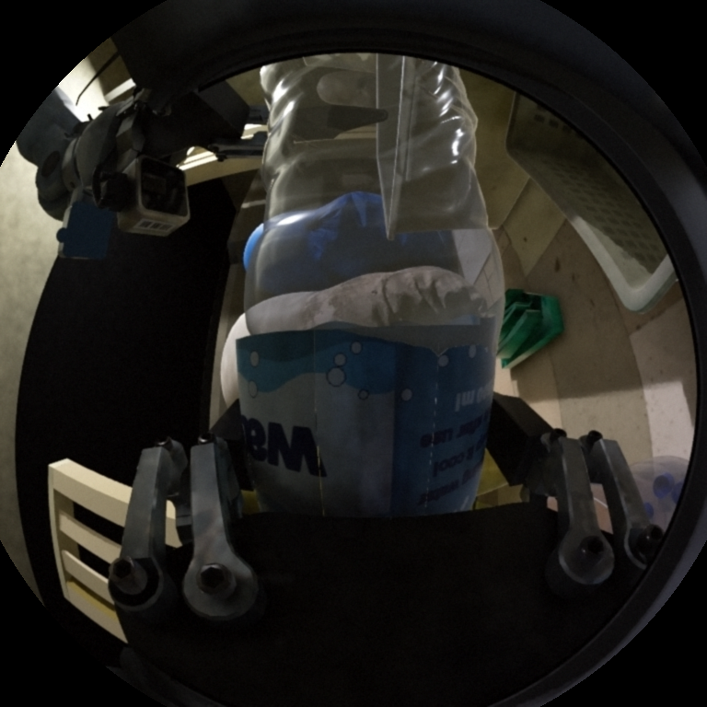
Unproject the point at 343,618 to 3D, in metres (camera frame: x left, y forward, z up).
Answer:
(0.001, 0.025, -0.035)

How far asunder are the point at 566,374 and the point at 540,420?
46.7 centimetres

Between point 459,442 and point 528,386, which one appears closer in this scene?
point 459,442

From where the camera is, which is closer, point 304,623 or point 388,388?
point 304,623

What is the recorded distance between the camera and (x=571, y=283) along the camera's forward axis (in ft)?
1.224

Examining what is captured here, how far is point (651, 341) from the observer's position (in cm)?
20.6

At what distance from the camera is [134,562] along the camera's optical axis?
0.066 ft

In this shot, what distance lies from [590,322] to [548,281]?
145 millimetres

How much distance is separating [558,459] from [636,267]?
0.907 ft

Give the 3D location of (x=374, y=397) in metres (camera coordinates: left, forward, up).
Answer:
(-0.004, 0.056, -0.009)

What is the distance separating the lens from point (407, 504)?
0.061m

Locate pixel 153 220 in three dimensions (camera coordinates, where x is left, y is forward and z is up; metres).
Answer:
(0.111, 0.112, 0.074)

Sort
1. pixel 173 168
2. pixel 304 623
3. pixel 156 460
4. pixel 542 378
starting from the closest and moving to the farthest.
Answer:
pixel 304 623 → pixel 156 460 → pixel 173 168 → pixel 542 378

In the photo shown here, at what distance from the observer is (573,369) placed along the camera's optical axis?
381 mm

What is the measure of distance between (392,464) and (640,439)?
423 millimetres

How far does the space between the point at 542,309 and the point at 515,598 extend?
0.552 meters

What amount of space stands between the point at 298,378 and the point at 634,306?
0.273m

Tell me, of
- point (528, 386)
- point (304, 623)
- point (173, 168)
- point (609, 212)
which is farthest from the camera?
point (528, 386)

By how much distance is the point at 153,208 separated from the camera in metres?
0.106

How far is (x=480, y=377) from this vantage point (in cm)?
6.4

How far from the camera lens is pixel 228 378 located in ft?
2.764

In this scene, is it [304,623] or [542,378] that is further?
[542,378]

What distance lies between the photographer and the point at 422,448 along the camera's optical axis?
0.060m
